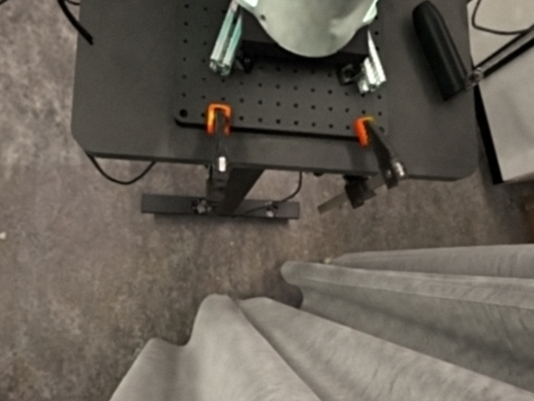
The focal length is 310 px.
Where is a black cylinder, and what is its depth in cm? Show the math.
Location: (450, 71)
Opposite edges: (421, 2), (466, 92)
Span in pixels = √((466 − 421)² + (92 − 2)²) = 101 px
Physical span ≈ 15.2 cm
Depth = focal length × physical span ÷ span in pixels = 310 × 15.2 ÷ 101 = 46.7 cm
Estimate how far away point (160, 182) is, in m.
1.260
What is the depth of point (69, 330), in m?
1.143
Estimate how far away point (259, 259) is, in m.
1.284
